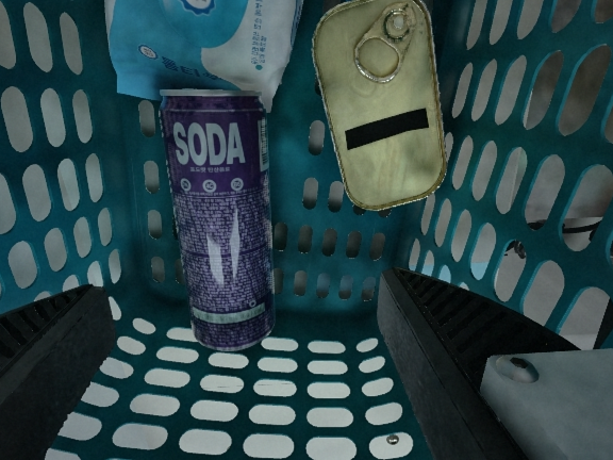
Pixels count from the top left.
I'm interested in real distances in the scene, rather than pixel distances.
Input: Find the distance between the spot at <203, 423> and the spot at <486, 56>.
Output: Best guess: 237 mm.
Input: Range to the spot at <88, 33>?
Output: Roughly 178 mm from the viewpoint.
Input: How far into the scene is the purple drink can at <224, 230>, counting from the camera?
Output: That's 183 mm.
